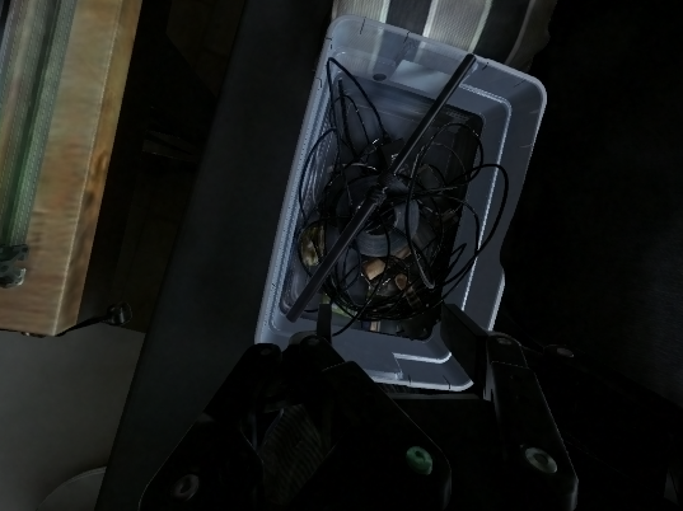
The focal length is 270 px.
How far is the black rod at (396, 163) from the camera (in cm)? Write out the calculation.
Real size: about 55.6 cm
Edges: (291, 322), (470, 53)
Size in pixels = sqrt((470 - 291)^2 + (322 - 53)^2) = 323 px
Distance = focal length * real size / size in pixels = 270 * 55.6 / 323 = 46.5 cm
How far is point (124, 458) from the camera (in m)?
0.530
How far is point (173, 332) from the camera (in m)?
0.534
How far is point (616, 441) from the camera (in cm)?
8.1
